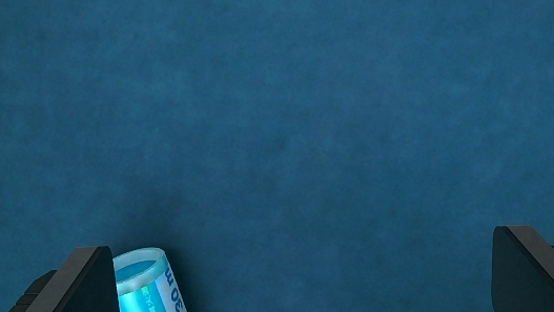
- point (424, 181) z-depth: 372 mm
- point (136, 283) depth from viewpoint: 346 mm
- point (168, 199) distance from lens: 379 mm
- point (168, 199) / point (313, 257) distance: 92 mm
- point (8, 97) depth estimate: 364 mm
